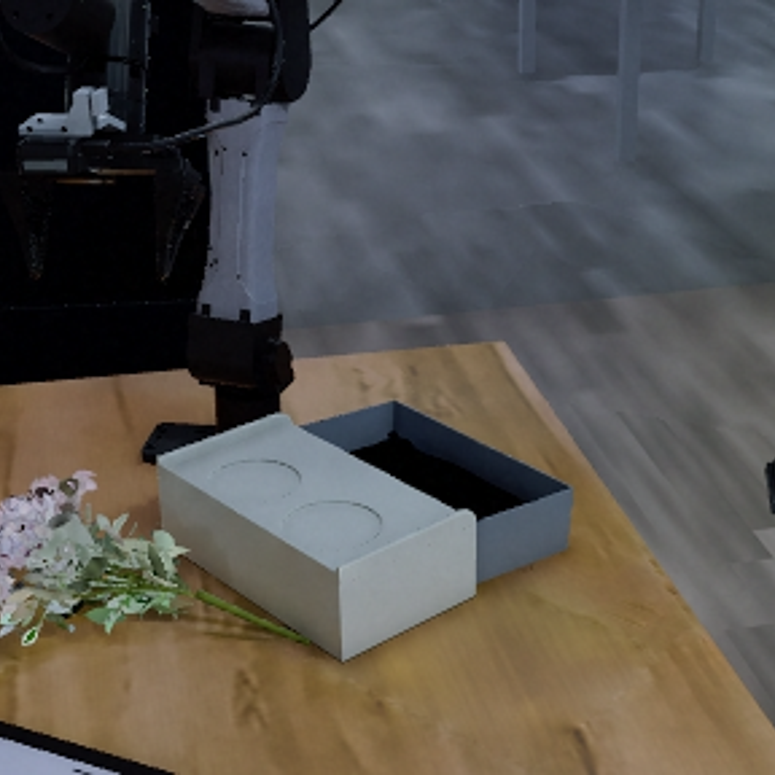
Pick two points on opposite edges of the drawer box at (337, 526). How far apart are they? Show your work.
Physical size ~ 28.6 cm
Edge pixels: (210, 574), (516, 459)
Apparent size = sqrt((516 - 210)**2 + (574 - 459)**2) = 327 px
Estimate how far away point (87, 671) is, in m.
1.197
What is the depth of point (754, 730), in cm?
112.6
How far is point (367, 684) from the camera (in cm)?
117.9
